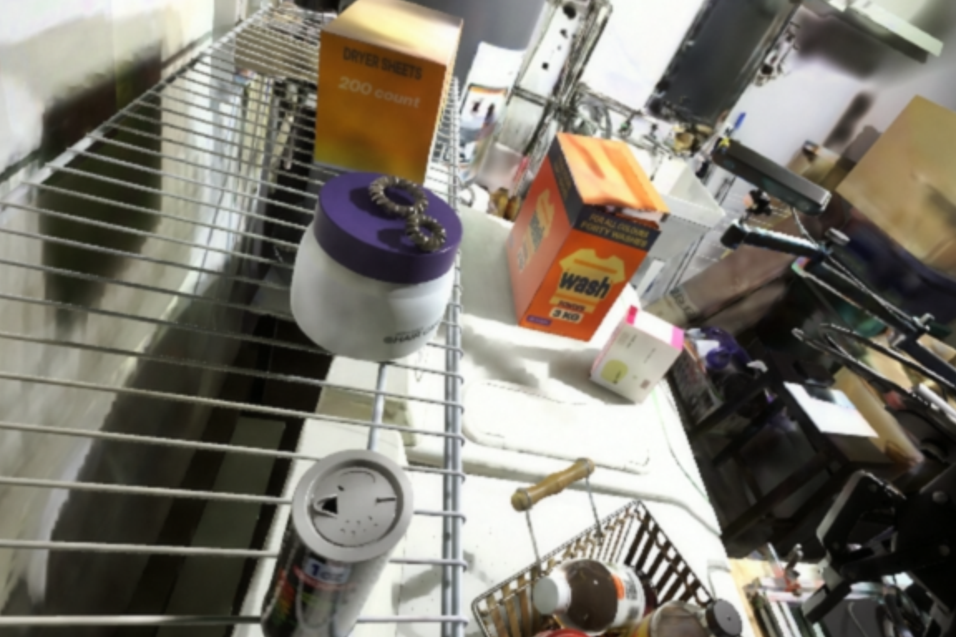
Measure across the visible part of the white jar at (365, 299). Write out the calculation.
Physical size ≈ 9.5 cm
Edge pixels: (292, 278), (439, 321)
Size in pixels = √((439 − 292)² + (321 − 278)²) = 153 px
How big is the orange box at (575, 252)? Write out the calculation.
Physical size ≈ 40.6 cm
Edge pixels: (539, 331), (626, 144)
Size in pixels = √((626 − 539)² + (331 − 144)²) = 206 px
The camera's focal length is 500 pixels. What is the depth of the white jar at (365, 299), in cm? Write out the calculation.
Distance from the camera = focal length × physical size ÷ size in pixels = 500 × 9.5 ÷ 153 = 31.0 cm
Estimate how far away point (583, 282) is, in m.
0.877
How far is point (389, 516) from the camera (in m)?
0.172
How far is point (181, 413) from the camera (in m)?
1.050
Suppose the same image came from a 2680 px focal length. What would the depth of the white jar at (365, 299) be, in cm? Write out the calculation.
Distance from the camera = focal length × physical size ÷ size in pixels = 2680 × 9.5 ÷ 153 = 166.4 cm
